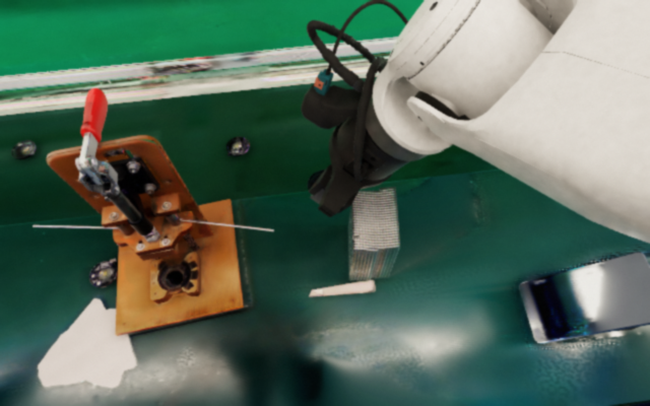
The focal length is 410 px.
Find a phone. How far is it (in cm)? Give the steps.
Location: (622, 299)
Edges: (581, 267), (599, 333)
Size in pixels = √((599 - 581)² + (333 - 267)²) = 68 px
True size ≈ 8.7 cm
Depth = focal length × true size / size in pixels = 410 × 8.7 / 68 = 52.5 cm
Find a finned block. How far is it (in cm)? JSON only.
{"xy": [373, 208], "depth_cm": 55.4}
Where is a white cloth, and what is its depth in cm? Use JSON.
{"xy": [89, 352], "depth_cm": 58.2}
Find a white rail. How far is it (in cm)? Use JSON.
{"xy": [308, 51], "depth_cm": 78.2}
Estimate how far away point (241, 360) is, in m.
0.574
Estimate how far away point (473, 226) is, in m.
0.669
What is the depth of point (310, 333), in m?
0.591
